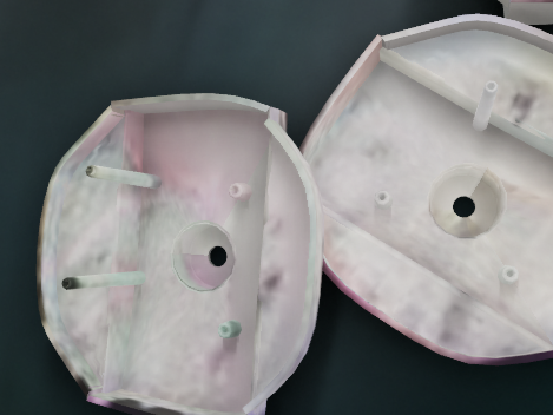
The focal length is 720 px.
(1) Can you estimate how far the white housing at (155, 192) is from pixel (535, 192) (centimetres)? Reply in plain English.
Solution: The distance from pixel (535, 192) to the white housing at (155, 192) is 13.5 cm.
(2) Depth-wise, pixel (441, 73) or pixel (138, 17): which comes first? Reply in plain English.
Solution: Of pixel (441, 73) and pixel (138, 17), the shallower in depth is pixel (441, 73).
(3) Quick one: pixel (127, 179) or pixel (51, 12), which is farther out from the camera? Reply in plain English.
Solution: Of pixel (51, 12) and pixel (127, 179), the more remote from the camera is pixel (51, 12).
(4) Work out how far pixel (435, 129) is from the camera's viewpoint. Give it in centimetres. Reply in plain English.
Solution: The camera's distance to pixel (435, 129) comes out to 25.0 cm.
(5) In this picture, how far from the camera is the white housing at (155, 192) (centimetres)? Reply in plain English.
Solution: The distance from the camera to the white housing at (155, 192) is 26.7 cm.
(6) Is pixel (535, 192) less than 40 cm away from where the picture was taken?
Solution: yes
